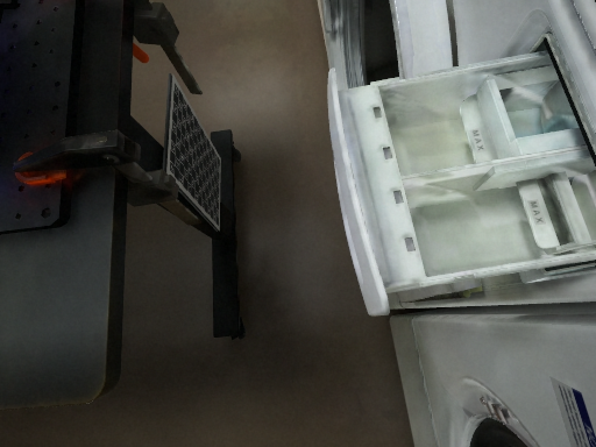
distance from camera to pixel [192, 353], in centimetres? Reply in plain English.
From the viewpoint of this photo, pixel [192, 353] is 100.5 centimeters away.
How far does pixel [20, 76] sit from pixel [238, 433], in centimetres? Reply in plain English.
A straight line from pixel [238, 433] to pixel [20, 76] would be 93.8 centimeters long.
How far off is pixel [238, 433] from whoever took this picture, in centimetres? Reply in plain English.
The depth of pixel [238, 433] is 94.2 centimeters.
Compute the depth of pixel [20, 76] in camera coordinates. (Unit: centimetres) Reply in plain English.
From where the picture was taken, pixel [20, 76] is about 33.7 centimeters away.
For this image, determine the depth of pixel [52, 111]. (Unit: centimetres) Reply in plain English.
The picture puts pixel [52, 111] at a depth of 32.4 centimeters.
